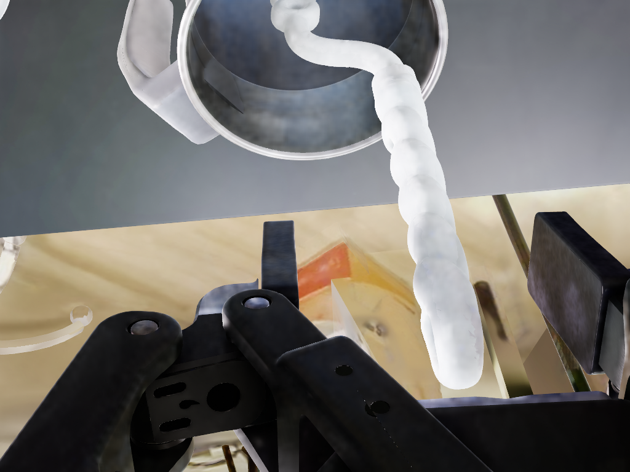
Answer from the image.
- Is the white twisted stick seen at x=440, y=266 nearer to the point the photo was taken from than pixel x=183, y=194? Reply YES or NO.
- YES
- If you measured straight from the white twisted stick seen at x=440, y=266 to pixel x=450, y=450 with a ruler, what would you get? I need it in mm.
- Best guess: 74 millimeters.
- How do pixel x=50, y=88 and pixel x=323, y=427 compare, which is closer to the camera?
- Pretty sure it's pixel x=323, y=427.
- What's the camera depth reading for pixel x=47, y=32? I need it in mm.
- Looks like 455 millimeters.
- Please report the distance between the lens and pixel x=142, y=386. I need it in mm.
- Close to 106 millimeters.
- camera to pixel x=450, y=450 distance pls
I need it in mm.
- 82 millimeters from the camera.
